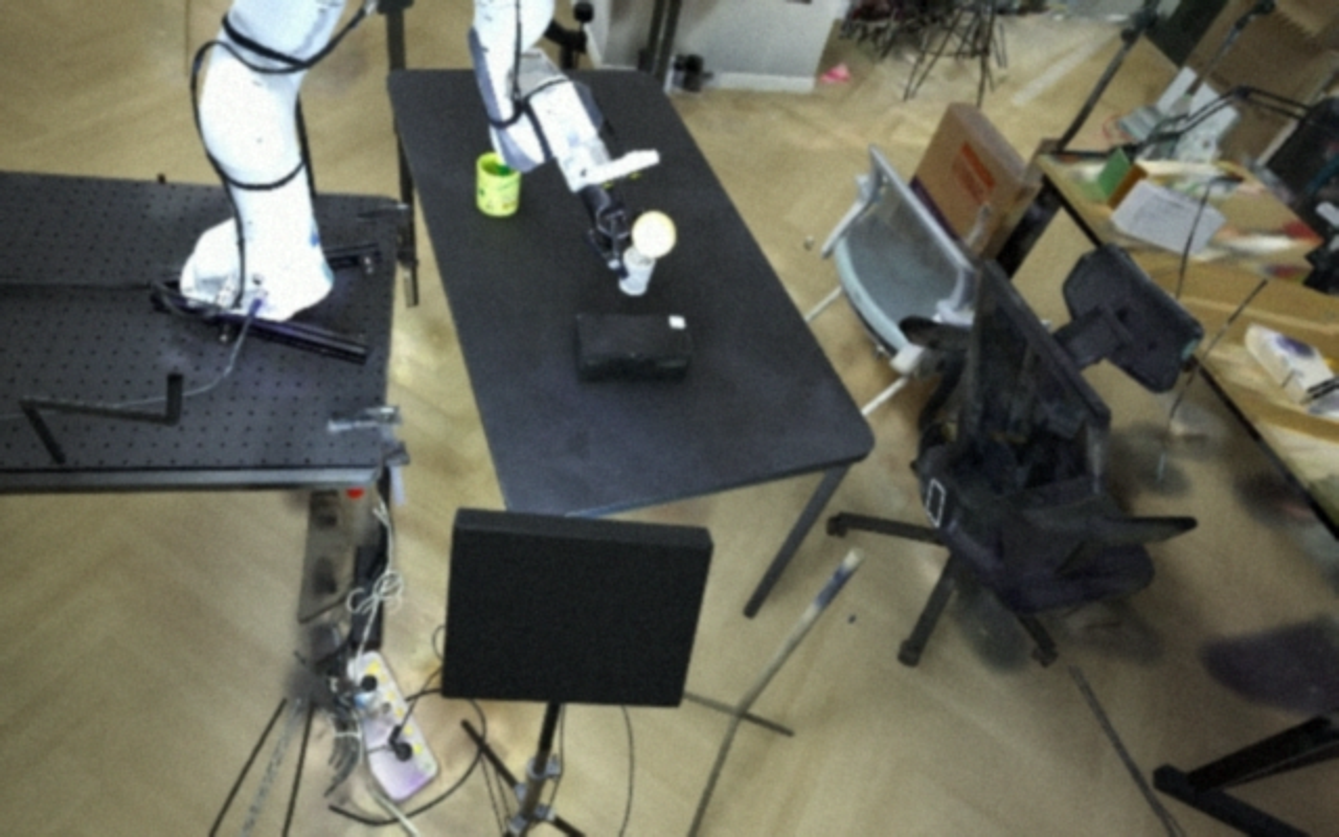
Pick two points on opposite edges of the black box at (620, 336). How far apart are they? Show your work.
Actual span ≈ 19.4 cm
Edges: (581, 336), (688, 336)
Span in pixels = 688 − 581 = 107 px
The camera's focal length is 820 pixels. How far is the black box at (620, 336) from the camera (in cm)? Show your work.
Depth = focal length × actual span / span in pixels = 820 × 19.4 / 107 = 148.7 cm
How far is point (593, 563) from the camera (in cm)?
85.1
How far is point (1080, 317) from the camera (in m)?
1.407
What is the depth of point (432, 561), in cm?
198.7
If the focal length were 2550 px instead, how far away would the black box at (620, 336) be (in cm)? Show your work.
Depth = focal length × actual span / span in pixels = 2550 × 19.4 / 107 = 462.3 cm
